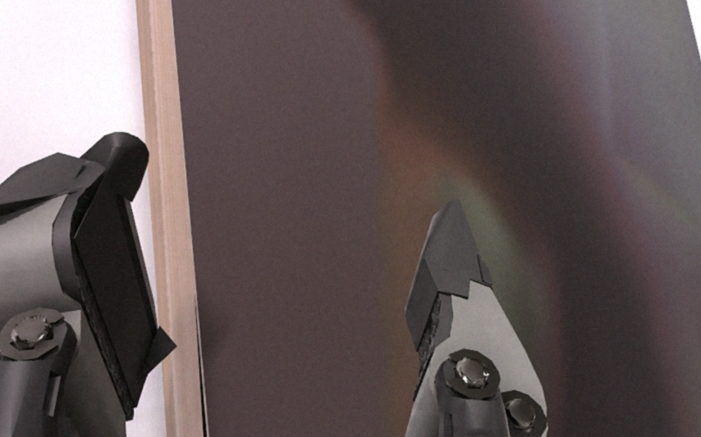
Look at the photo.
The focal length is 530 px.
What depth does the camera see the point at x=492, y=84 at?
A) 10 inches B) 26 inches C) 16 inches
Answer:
A
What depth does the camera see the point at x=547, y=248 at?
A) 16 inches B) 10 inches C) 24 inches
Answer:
B
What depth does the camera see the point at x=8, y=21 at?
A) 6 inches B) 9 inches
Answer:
A
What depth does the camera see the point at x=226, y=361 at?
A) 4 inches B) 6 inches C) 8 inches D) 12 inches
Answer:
B
